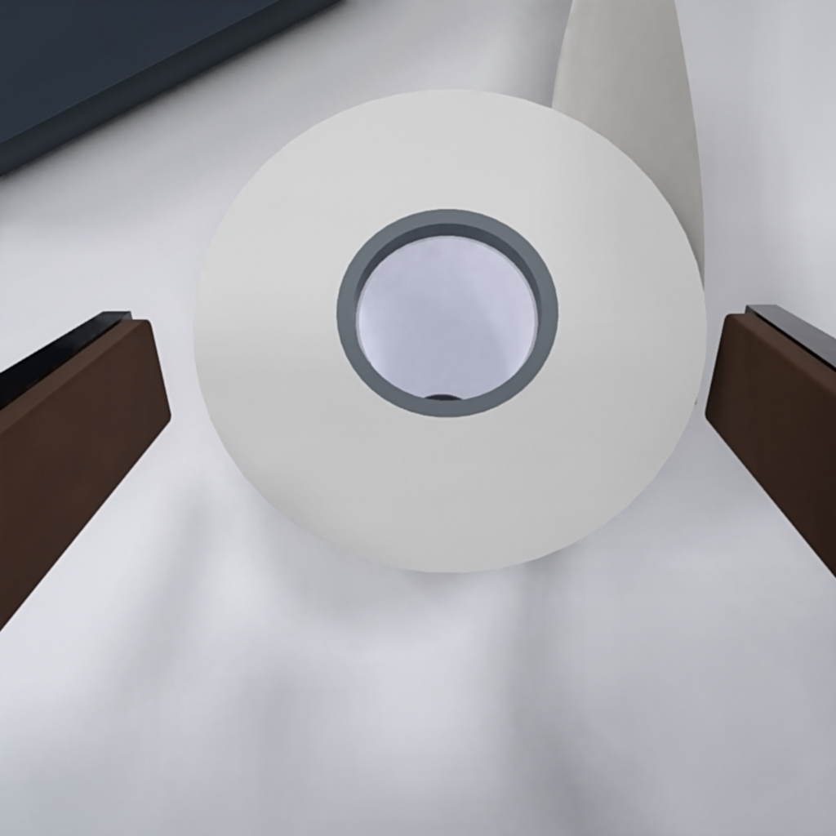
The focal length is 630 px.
> The gripper needs to line up with the point at x=169, y=28; what side-to-side move does that take? Give it in cm. Answer in a sentence.
It comes to 6.9 cm left.
> The gripper needs to line up with the point at x=554, y=144; what side-to-side move does that take? Give it in cm. Answer in a sentence.
It comes to 1.5 cm right.
> The gripper needs to line up with the point at x=316, y=82; what side-to-side move does that take? Give it in cm. Answer in a sentence.
It comes to 3.5 cm left.
> How far away along the pointing direction is the point at x=316, y=82 from the gripper fingertips? Give it in cm. Tell me briefly.
Around 12.9 cm to go.
> What's the approach-axis offset to the point at x=169, y=28 from the fingertips? Give it in cm. Answer in a sentence.
It's 11.0 cm.
